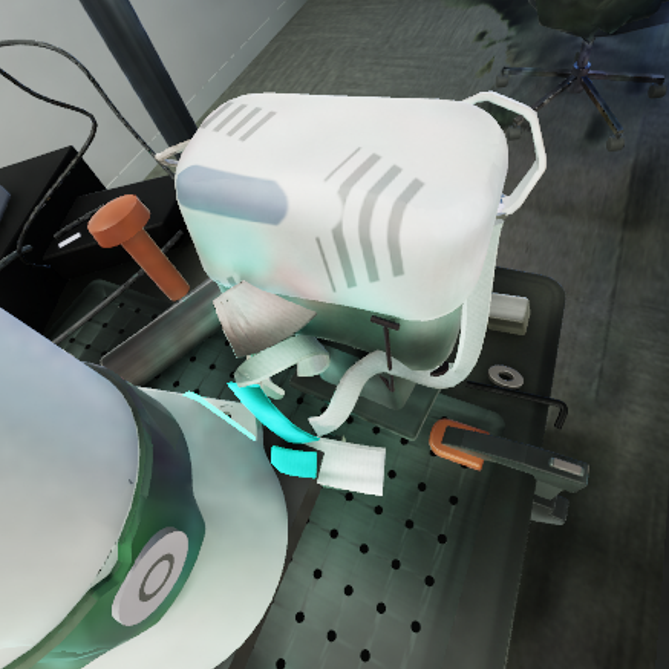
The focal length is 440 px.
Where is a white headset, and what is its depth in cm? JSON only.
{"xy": [355, 221], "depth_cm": 19.0}
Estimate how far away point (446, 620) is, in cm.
27.6
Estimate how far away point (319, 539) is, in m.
0.313
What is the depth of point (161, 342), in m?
0.399
